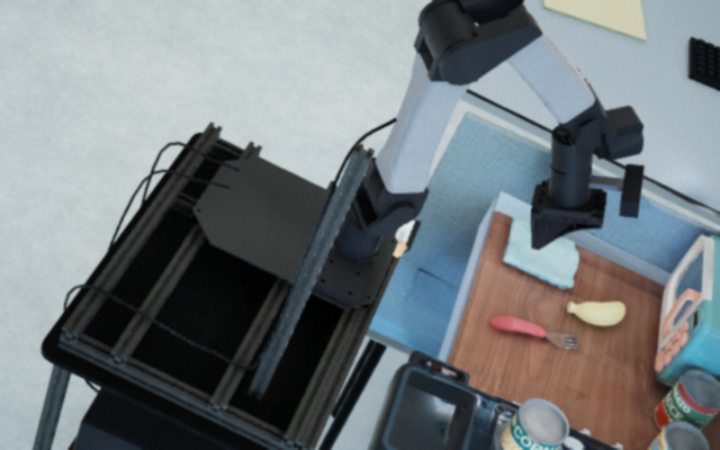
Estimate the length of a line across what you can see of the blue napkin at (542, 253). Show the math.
Real size ~ 11.3 cm
Opposite edges: (508, 238), (576, 269)
Size in the image = sqrt((576 - 508)**2 + (269 - 238)**2) = 75 px
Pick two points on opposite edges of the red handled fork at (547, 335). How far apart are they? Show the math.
Real size ~ 13.5 cm
Opposite edges: (491, 318), (579, 345)
Size in the image = sqrt((579 - 491)**2 + (345 - 318)**2) = 92 px
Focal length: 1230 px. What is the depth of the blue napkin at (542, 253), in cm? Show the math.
Depth = focal length * real size / size in the image = 1230 * 11.3 / 75 = 185.3 cm
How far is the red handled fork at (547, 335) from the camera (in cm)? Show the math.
Depth = focal length * real size / size in the image = 1230 * 13.5 / 92 = 180.5 cm
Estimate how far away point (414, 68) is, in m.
1.504
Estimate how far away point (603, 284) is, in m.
1.867
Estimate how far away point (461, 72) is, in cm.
144.4
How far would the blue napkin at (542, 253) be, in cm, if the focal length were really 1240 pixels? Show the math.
Depth = focal length * real size / size in the image = 1240 * 11.3 / 75 = 186.8 cm
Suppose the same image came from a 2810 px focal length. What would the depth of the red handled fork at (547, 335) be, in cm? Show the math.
Depth = focal length * real size / size in the image = 2810 * 13.5 / 92 = 412.3 cm
